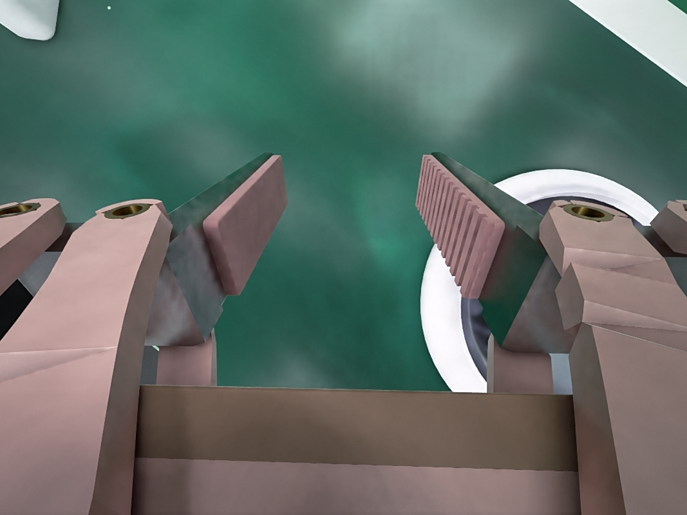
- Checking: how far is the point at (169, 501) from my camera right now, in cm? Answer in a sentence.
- Relative to the camera, the point at (169, 501) sits at a depth of 1.6 centimetres.
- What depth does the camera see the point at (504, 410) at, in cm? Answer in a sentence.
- Along the camera's viewing axis, the point at (504, 410) is 2.0 centimetres out.
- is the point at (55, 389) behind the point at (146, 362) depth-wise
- no
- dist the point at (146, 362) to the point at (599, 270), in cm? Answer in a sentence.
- A straight line from the point at (146, 362) to the point at (599, 270) would be 76.0 centimetres long.
